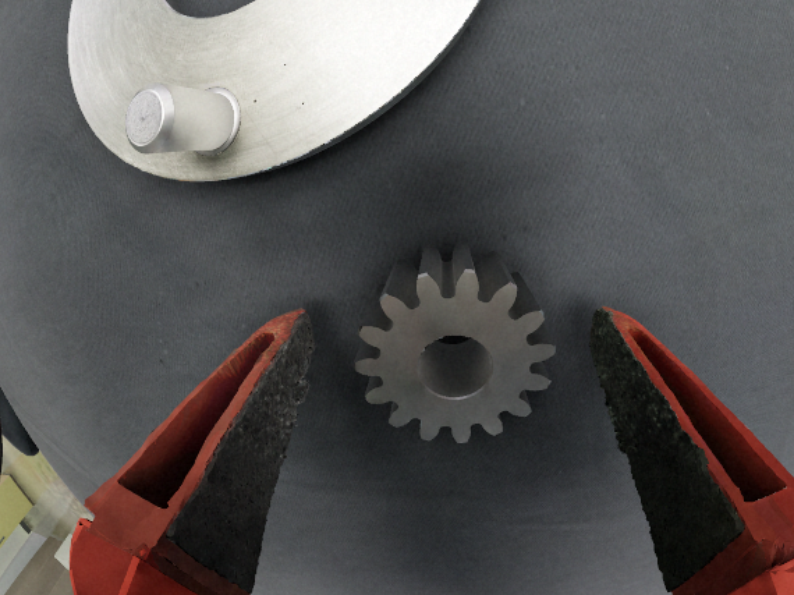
Input: From the tips of the fingers, how far forward along the approach axis is the silver carrier plate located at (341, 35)?
Output: 2.2 cm
Input: what sideways move puts the gripper in line with point (77, 290)?
Output: 14.1 cm to the left
Input: I need to know whether point (741, 308) is less than 6 cm from the hand's fingertips. True or false?
Output: false
